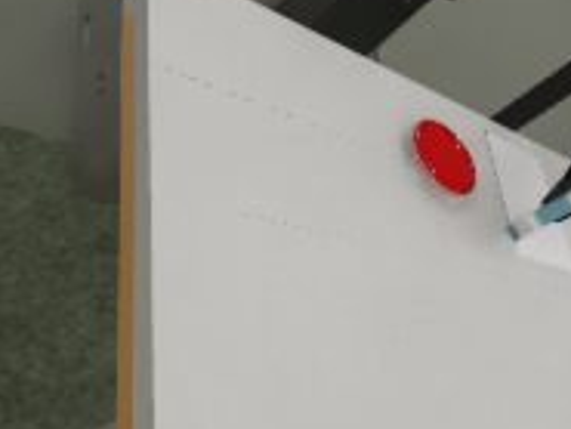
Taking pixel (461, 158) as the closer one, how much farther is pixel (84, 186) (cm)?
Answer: Around 56 cm.
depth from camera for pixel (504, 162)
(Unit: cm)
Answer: Around 65 cm.
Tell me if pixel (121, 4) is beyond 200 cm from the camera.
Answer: No.
